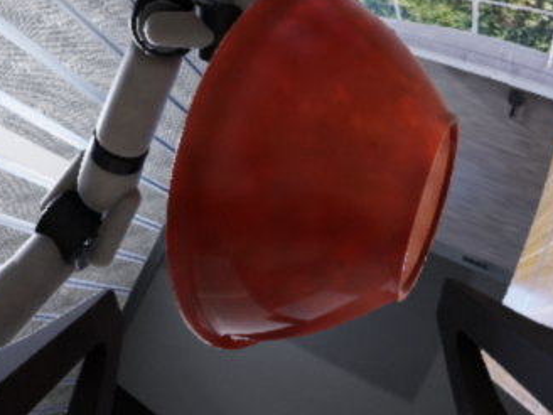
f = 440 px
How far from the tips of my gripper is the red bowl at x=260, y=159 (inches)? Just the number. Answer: 1.6
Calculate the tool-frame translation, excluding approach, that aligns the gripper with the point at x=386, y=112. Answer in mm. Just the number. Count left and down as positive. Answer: [-33, -42]
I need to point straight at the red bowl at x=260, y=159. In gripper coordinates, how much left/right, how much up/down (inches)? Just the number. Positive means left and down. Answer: [0.2, -1.3]
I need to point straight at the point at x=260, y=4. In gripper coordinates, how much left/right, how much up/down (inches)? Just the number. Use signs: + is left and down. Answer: [0.2, -2.8]
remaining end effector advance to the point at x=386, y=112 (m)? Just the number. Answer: 0.036
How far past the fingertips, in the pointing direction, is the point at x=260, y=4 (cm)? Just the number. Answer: 4.9
